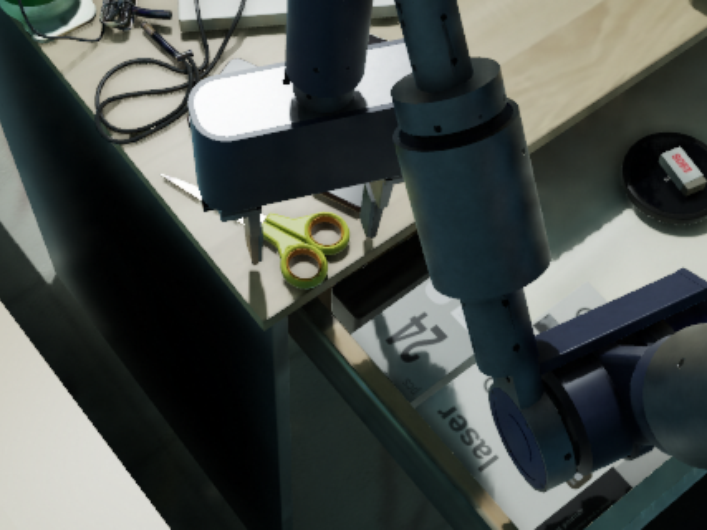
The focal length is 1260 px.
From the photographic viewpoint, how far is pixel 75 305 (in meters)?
1.718

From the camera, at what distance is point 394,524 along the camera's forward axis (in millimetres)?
1588

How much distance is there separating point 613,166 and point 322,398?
0.700 meters

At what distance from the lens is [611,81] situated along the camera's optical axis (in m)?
1.000

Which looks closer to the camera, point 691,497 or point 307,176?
point 307,176

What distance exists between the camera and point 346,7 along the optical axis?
0.652m

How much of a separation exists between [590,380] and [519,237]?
0.123m

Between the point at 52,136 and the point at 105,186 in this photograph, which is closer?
the point at 105,186

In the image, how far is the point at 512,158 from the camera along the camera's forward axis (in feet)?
2.220

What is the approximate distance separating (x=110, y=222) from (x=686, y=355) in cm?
71.1

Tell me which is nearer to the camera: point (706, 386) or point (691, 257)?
point (706, 386)

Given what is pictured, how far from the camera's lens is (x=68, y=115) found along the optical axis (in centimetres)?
109.1

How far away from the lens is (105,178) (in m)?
1.110

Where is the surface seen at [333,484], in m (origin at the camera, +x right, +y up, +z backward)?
(-0.025, -0.281, -1.610)

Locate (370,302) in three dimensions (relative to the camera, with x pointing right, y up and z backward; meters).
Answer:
(0.013, -0.028, -0.960)

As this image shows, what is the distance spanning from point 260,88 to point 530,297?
1.167ft

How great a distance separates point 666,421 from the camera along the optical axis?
636mm
